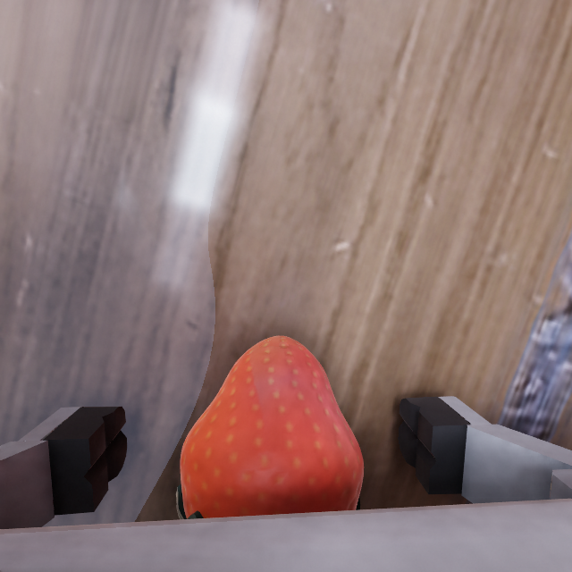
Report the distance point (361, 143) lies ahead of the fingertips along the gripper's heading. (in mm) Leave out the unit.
6
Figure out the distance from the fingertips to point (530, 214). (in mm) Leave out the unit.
100
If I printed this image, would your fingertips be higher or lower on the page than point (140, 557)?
higher
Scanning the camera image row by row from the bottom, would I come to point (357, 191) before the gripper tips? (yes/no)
no
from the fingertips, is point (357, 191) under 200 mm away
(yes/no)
yes
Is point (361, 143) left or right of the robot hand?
right
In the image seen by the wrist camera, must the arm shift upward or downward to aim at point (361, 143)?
up
